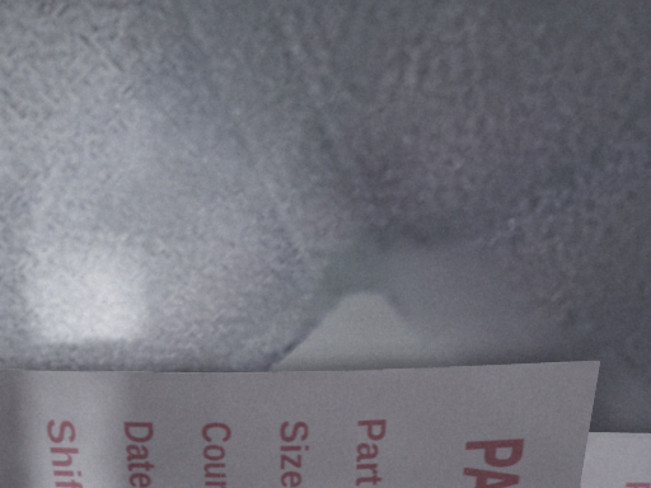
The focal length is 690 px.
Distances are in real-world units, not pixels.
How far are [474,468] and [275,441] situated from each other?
0.030 meters

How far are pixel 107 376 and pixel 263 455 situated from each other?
0.025 m

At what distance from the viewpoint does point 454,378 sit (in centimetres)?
9.6

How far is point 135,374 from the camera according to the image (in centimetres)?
9.4

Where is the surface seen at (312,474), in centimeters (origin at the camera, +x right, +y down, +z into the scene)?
(-0.2, 3.3, 10.0)

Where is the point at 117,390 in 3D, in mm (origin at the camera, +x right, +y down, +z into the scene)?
(-28, 20, 94)

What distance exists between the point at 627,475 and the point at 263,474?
0.187 feet

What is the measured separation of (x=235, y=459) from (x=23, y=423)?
3.0cm

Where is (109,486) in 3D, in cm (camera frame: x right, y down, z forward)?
(-3.1, 3.5, 10.0)

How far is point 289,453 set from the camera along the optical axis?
3.87 inches

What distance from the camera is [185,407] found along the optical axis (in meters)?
0.095

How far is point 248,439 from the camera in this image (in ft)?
0.319

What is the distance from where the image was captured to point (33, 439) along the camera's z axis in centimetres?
9.7

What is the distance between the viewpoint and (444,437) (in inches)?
3.92

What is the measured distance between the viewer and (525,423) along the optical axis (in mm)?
100

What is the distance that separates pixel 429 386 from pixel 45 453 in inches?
2.17

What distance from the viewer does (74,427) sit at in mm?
97
